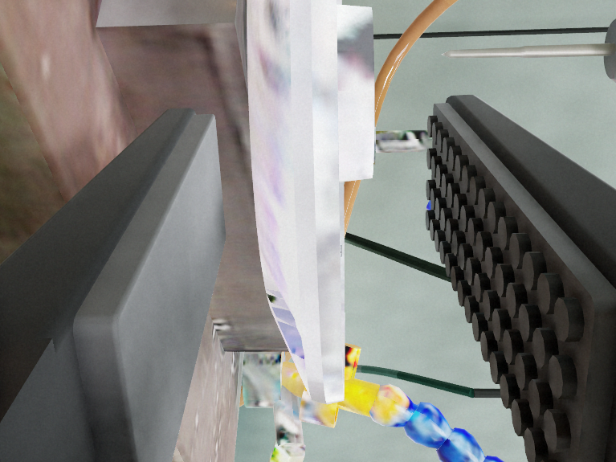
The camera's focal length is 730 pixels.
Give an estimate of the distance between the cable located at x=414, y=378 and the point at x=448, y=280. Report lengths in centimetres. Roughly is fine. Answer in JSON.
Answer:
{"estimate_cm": 17}
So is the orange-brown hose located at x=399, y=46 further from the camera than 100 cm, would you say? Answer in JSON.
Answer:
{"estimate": false}
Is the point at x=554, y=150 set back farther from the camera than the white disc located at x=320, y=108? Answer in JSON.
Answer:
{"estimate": false}
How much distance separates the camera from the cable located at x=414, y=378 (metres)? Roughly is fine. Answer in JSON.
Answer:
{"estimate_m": 0.80}
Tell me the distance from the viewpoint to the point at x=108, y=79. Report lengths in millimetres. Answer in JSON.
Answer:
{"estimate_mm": 133}
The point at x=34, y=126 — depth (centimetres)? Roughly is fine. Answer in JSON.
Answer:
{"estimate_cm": 10}
